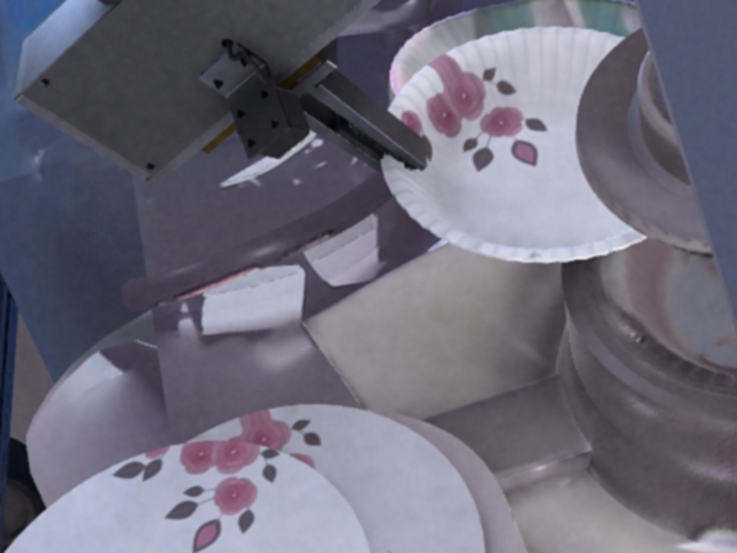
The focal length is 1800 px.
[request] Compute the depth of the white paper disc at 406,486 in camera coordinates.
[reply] Approx. 0.834 m
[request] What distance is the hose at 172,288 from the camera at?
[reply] Approx. 1.016 m
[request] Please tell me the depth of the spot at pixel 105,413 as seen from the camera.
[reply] Approx. 1.153 m
